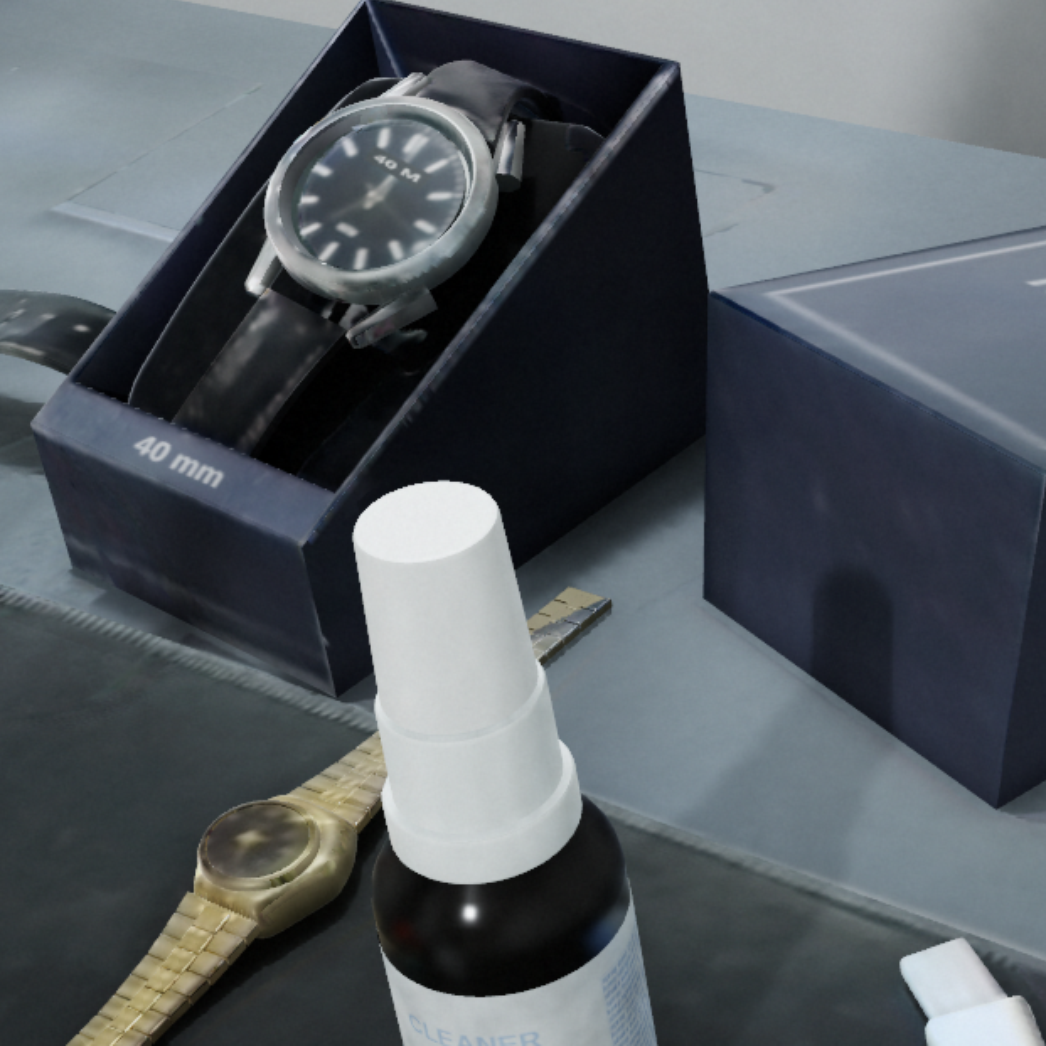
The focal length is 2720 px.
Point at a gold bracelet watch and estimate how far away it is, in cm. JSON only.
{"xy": [253, 885], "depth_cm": 42.2}
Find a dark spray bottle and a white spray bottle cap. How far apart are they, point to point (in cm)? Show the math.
Dark spray bottle: pixel (469, 960), depth ≈ 34.6 cm
White spray bottle cap: pixel (479, 642), depth ≈ 33.0 cm
Difference in the image plane ≈ 4.2 cm
Depth difference = 34.6 - 33.0 = 1.6 cm
Total distance = sqrt(difference in the image plane^2 + depth difference^2) = sqrt(4.2^2 + 1.6^2) = 4.5 cm
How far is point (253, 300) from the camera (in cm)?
51.2
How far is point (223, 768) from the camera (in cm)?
46.3
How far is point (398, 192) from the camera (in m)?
0.491
